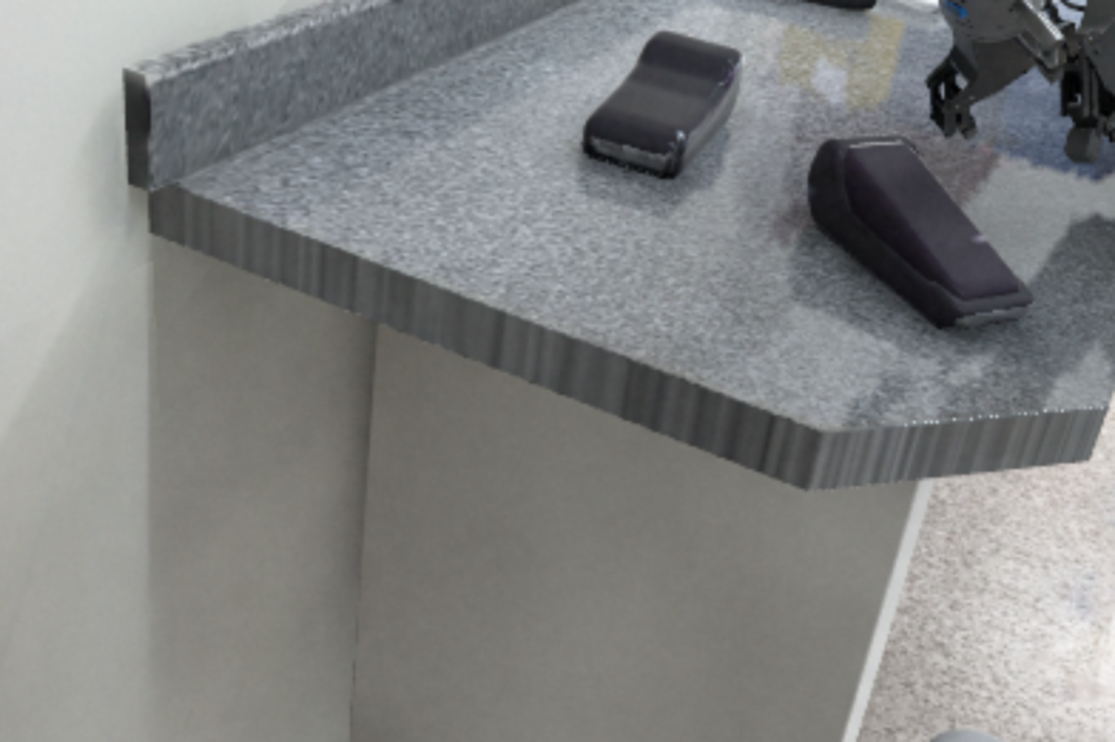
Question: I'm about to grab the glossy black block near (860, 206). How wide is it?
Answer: About 76 millimetres

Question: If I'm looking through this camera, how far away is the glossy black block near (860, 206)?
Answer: About 911 millimetres

